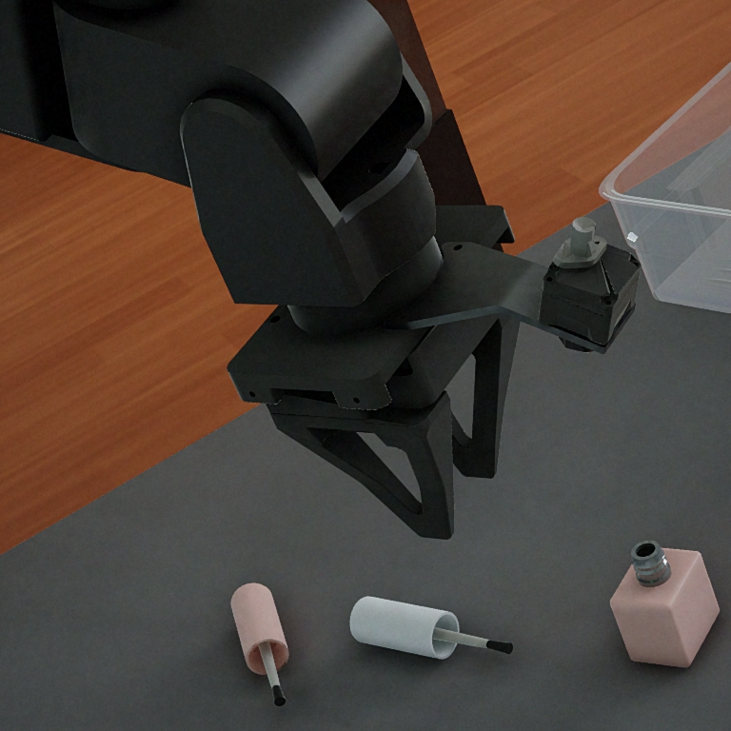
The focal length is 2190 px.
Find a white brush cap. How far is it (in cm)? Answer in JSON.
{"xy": [441, 625], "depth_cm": 86.3}
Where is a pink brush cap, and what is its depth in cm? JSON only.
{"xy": [250, 612], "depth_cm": 89.2}
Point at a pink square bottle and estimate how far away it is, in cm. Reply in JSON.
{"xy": [674, 582], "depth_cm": 79.7}
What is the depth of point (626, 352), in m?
0.986
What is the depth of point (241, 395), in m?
0.761
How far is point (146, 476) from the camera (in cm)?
103.9
